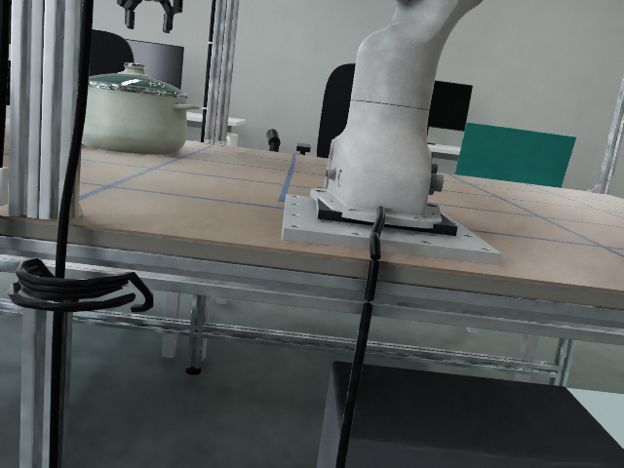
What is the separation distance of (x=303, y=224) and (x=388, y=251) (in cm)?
10.1

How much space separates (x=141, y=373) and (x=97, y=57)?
1.594 metres

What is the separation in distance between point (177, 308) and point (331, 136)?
121.4 cm

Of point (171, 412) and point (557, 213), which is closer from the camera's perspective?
point (557, 213)

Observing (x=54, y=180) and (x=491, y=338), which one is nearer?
(x=54, y=180)

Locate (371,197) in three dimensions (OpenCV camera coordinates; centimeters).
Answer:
(7.3, -4.5, 70.5)

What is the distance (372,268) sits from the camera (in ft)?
1.919

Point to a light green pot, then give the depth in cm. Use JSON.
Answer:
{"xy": [153, 118], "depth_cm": 122.5}

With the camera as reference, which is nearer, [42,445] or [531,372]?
[42,445]

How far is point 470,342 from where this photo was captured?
247.9 cm

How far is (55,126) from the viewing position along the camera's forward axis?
578mm

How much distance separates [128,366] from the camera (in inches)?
74.08

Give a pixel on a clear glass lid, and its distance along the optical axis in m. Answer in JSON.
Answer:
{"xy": [133, 82], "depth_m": 1.213}

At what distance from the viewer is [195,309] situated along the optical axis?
1.834 metres

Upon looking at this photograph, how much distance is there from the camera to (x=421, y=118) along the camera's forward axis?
2.538 ft

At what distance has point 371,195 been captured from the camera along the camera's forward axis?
705mm

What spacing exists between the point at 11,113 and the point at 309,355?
1.699 metres

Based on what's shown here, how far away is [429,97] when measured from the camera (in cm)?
78.2

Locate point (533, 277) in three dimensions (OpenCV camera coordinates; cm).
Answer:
(23.7, 4.6, 61.7)
